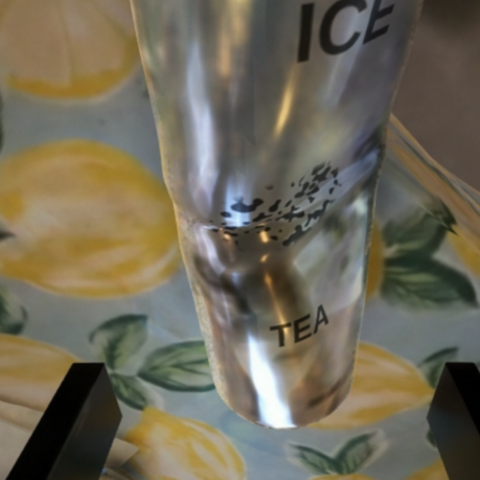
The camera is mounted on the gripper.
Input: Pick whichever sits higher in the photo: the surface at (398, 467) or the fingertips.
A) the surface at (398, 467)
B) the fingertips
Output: B)
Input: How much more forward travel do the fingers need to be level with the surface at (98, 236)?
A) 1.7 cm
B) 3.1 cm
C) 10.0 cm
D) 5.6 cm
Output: D)
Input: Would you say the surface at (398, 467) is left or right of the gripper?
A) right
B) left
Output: A)
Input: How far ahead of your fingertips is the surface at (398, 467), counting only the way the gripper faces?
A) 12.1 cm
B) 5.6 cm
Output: B)
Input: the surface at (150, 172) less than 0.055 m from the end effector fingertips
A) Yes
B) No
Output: B)
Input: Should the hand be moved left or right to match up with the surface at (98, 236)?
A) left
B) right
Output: A)
